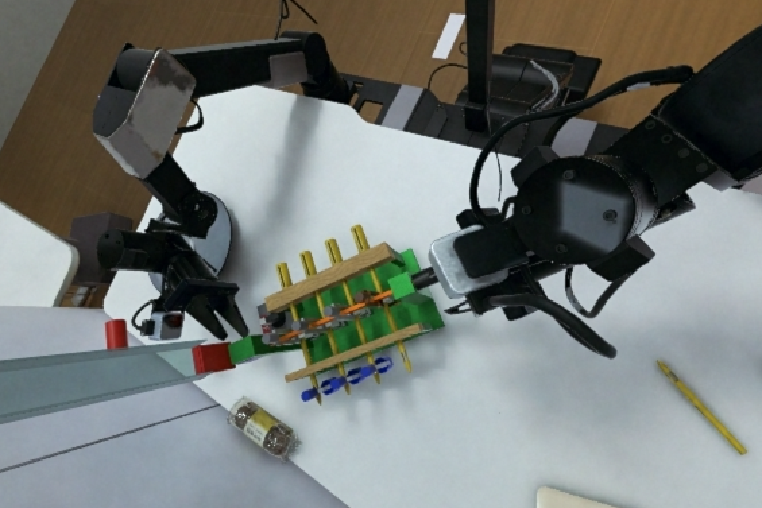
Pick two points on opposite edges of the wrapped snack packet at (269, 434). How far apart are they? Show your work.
Real size ≈ 13.2 cm
Edges: (232, 405), (293, 452)
Size in the image = sqrt((293 - 232)^2 + (452 - 405)^2) = 77 px
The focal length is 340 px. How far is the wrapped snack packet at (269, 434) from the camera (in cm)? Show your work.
Distance from the camera = focal length * real size / size in the image = 340 * 13.2 / 77 = 58.3 cm
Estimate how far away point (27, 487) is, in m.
0.331
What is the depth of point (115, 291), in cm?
76.0
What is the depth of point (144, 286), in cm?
73.0
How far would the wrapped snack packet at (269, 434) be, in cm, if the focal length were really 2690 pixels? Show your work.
Distance from the camera = focal length * real size / size in the image = 2690 * 13.2 / 77 = 461.1 cm
